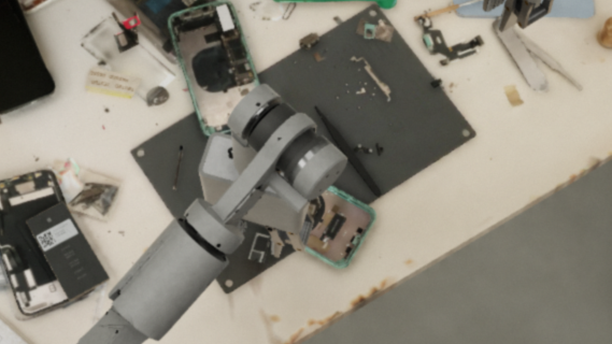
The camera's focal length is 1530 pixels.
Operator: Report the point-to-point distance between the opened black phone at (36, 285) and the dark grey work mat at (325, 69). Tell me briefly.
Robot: ~0.39 m
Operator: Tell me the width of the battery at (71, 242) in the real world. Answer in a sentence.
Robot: I'd put it at 0.05 m.
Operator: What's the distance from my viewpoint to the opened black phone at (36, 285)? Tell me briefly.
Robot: 1.56 m.
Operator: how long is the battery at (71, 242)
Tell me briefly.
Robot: Best guess, 0.10 m.
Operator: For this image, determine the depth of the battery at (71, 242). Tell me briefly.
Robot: Roughly 1.57 m.
